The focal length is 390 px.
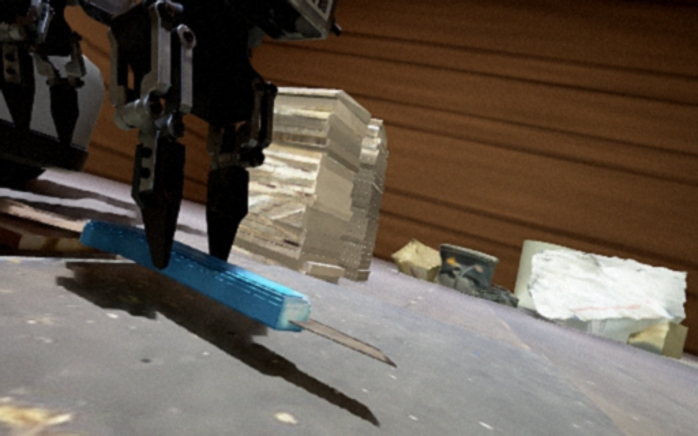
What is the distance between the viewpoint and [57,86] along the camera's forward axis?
39.1cm

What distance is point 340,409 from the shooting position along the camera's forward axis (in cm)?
14.4

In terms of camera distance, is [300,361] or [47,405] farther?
[300,361]

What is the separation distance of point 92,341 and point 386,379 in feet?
0.423

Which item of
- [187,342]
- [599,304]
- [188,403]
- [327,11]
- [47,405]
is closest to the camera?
[47,405]

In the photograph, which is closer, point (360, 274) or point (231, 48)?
point (231, 48)

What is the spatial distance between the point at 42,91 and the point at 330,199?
1.539 ft

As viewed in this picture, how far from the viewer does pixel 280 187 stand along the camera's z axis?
0.620 meters

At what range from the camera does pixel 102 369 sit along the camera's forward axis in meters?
0.121

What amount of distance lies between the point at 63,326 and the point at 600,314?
1672 mm

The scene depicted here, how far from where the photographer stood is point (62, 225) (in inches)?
12.98

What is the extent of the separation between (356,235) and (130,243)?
581 millimetres

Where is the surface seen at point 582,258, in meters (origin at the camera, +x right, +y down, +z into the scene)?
(1.031, 0.177, 1.702)

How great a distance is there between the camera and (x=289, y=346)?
19.9 centimetres

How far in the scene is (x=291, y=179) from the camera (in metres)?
0.607

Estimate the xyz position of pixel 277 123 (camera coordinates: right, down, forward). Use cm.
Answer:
(-12.0, -15.8, 64.6)

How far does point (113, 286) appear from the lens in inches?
8.32

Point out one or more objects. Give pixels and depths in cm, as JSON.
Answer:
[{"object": "blue utility knife", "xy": [214, 278], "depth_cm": 17.4}]
